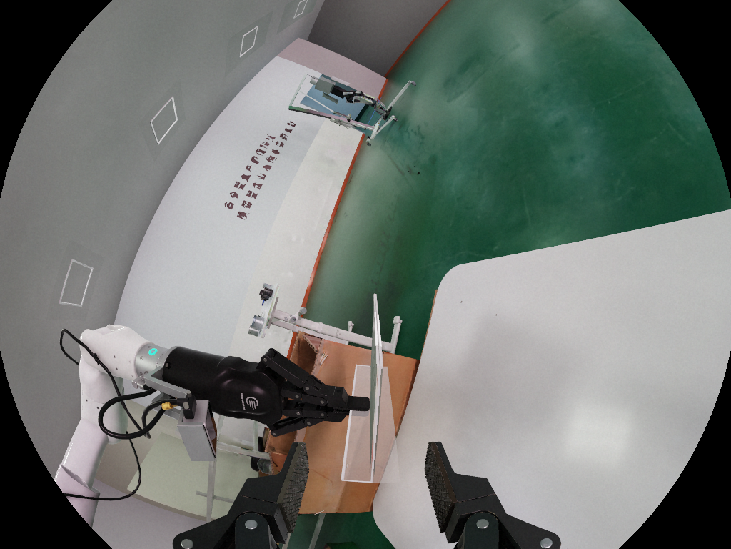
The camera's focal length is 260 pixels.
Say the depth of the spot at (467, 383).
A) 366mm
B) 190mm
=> A) 366mm
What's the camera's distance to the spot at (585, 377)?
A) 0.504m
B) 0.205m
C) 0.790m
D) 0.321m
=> B) 0.205m
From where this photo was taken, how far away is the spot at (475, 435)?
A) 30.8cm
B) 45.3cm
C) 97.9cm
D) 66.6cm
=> A) 30.8cm
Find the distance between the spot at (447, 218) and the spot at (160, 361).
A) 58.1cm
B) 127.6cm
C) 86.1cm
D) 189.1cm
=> D) 189.1cm
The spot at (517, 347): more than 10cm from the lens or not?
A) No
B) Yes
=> B) Yes
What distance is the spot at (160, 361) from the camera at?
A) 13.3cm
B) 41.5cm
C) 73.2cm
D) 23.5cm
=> D) 23.5cm
